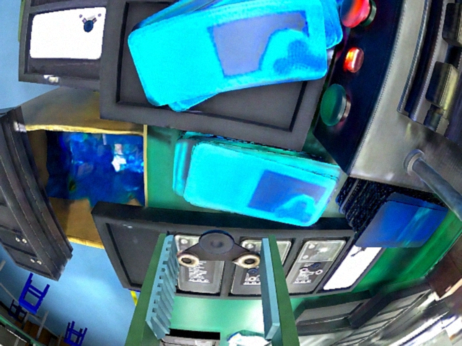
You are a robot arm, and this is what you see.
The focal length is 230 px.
Input: How far forward is the blue phone cover near <170, 13>, measured from the fingertips along where the gripper points?
Output: about 117 mm
Input: distance left right from fingers to the blue phone cover near <170, 13>?
Output: left: 40 mm
